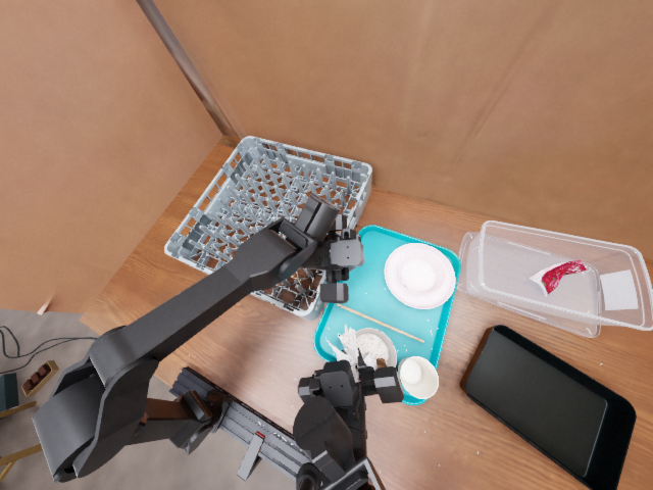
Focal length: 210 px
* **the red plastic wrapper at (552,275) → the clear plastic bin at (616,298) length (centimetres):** 11.0
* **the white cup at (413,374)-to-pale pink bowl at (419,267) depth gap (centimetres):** 9.2
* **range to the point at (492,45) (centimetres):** 32.7
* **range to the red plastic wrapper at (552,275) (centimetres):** 54.5
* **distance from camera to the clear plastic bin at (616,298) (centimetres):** 48.0
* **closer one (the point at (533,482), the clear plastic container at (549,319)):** point at (533,482)
